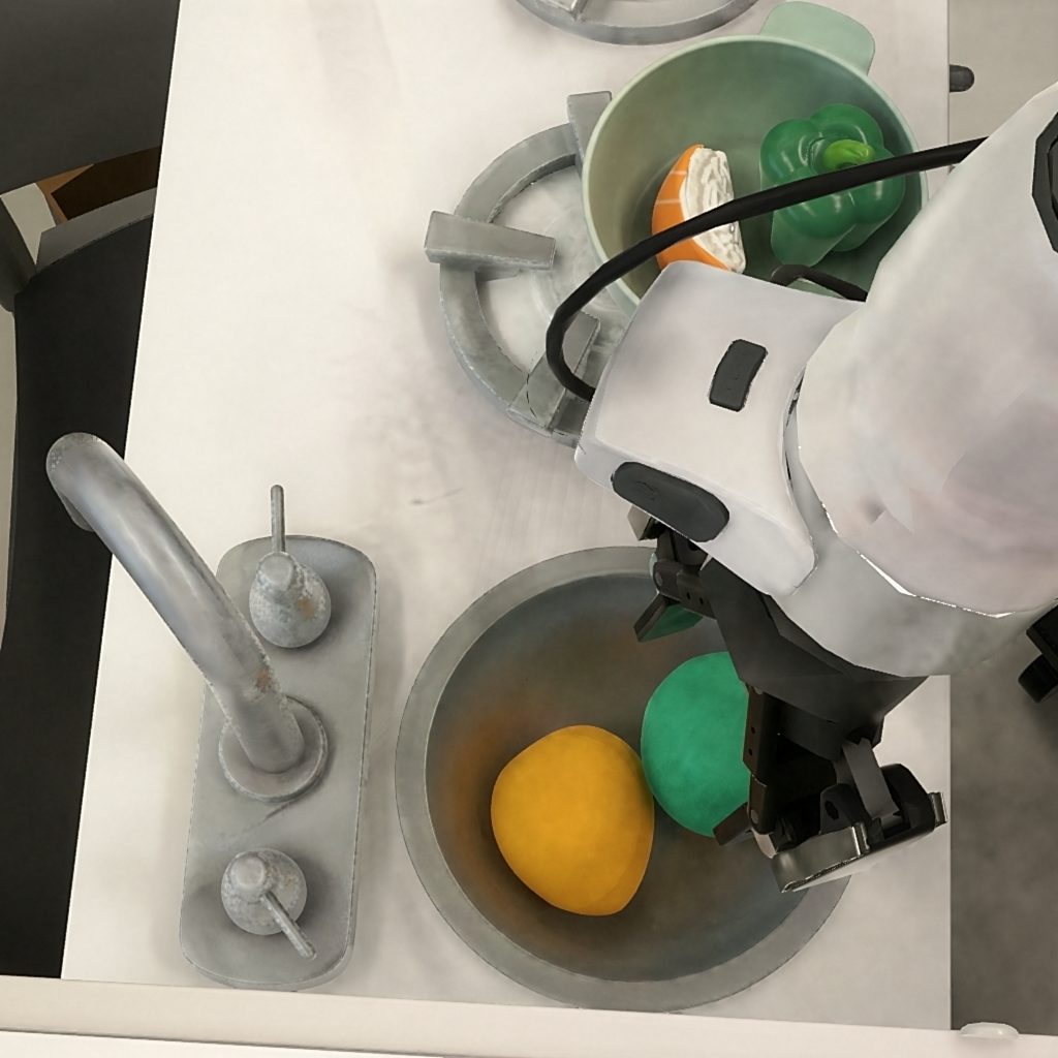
Q: From the camera's point of view, which is nearer: the yellow-orange toy seen at (604, 806) or the tap spout?
A) the tap spout B) the yellow-orange toy
A: A
Q: To pick up the yellow-orange toy seen at (604, 806), how wide is it across?
A) 9.8 inches B) 4.7 inches C) 1.1 inches D) 2.3 inches
A: D
Q: distance from camera to the tap knob seen at (248, 894)?
A) 3.7 inches B) 7.2 inches C) 26.9 inches D) 13.9 inches
A: C
